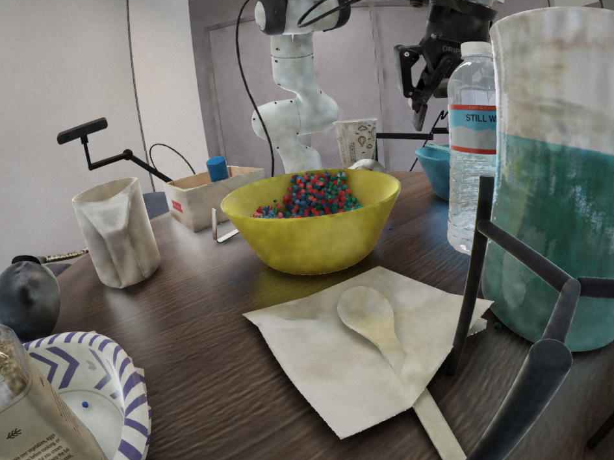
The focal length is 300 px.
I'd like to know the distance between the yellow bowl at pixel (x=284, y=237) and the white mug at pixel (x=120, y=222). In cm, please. Approx. 14.9 centimeters
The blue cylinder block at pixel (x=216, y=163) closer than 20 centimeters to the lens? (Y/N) N
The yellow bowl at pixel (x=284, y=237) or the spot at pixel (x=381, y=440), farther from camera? The yellow bowl at pixel (x=284, y=237)
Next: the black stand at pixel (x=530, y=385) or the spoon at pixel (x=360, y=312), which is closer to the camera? The black stand
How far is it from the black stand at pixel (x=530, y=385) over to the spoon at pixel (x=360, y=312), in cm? Approx. 18.5 centimeters
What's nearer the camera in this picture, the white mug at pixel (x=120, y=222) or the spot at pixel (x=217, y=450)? The spot at pixel (x=217, y=450)
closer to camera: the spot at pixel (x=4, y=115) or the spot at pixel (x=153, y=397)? The spot at pixel (x=153, y=397)
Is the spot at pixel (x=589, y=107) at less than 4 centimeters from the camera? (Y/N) N
